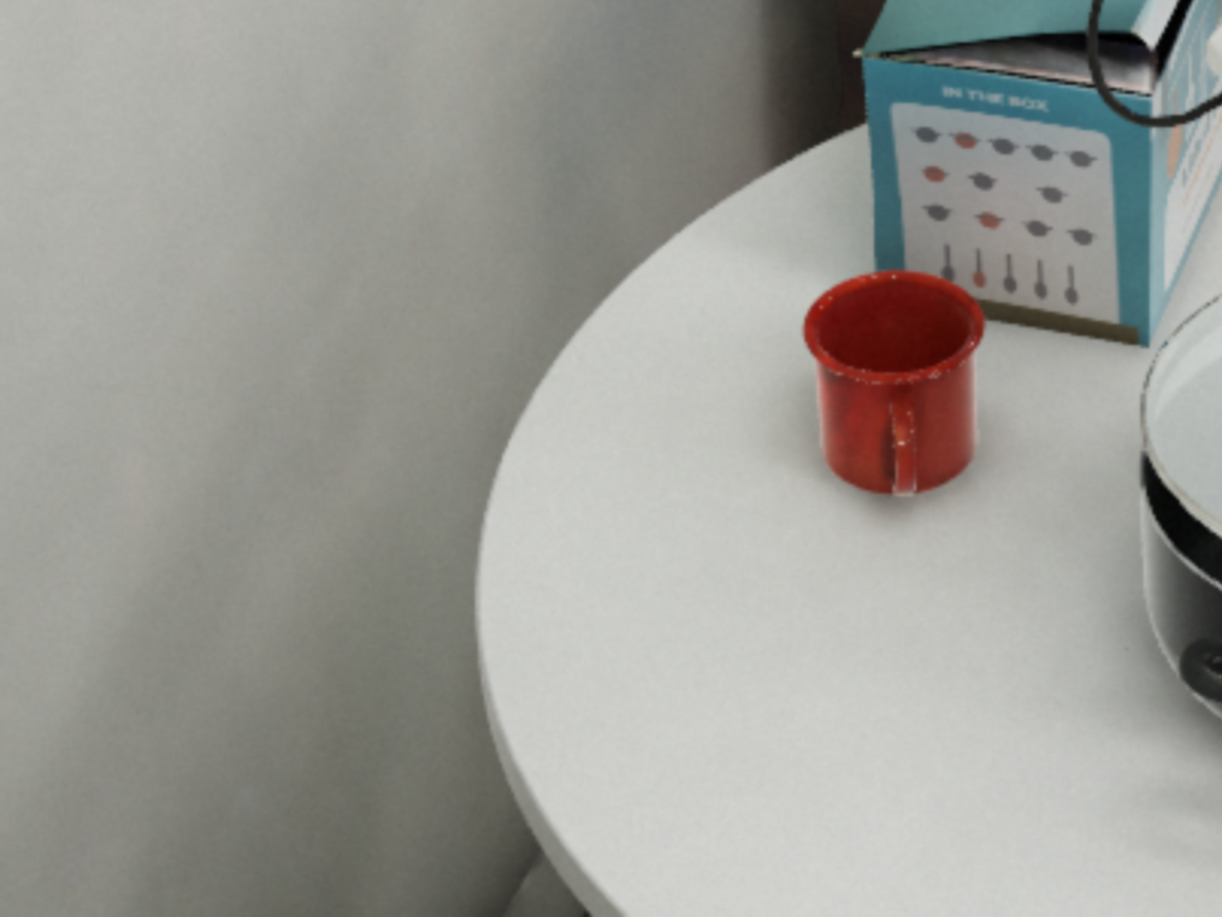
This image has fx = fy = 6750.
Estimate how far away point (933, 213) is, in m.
3.481
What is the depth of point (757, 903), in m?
3.165
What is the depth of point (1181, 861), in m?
3.179
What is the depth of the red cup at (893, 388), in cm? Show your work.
Physical size ≈ 12.0 cm
Edge pixels: (893, 269), (893, 496)
Apparent size = 496 - 269 = 227 px
Distance from the camera = focal length · physical size / apparent size = 6750 · 12.0 / 227 = 356.8 cm
